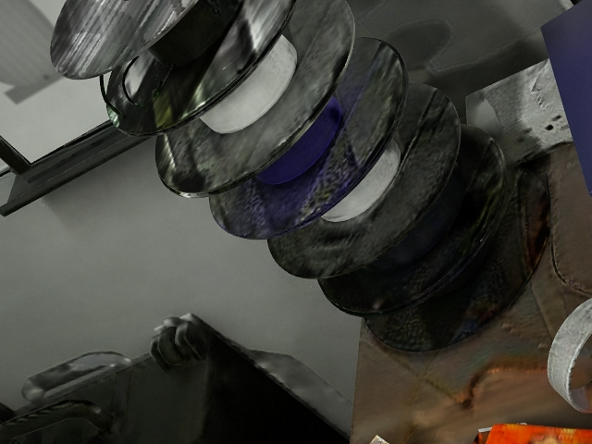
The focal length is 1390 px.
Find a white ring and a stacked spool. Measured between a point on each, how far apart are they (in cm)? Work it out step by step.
White ring: pixel (577, 320), depth: about 99.4 cm
Stacked spool: pixel (467, 215), depth: about 116.9 cm
Difference across the image: about 9.0 cm
Depth difference = 116.9 - 99.4 = 17.5 cm
Straight-line distance = sqrt(difference across the image^2 + depth difference^2) = sqrt(9.0^2 + 17.5^2) = 19.7 cm
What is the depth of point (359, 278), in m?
1.216
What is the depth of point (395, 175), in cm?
115.8
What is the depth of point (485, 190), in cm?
117.3
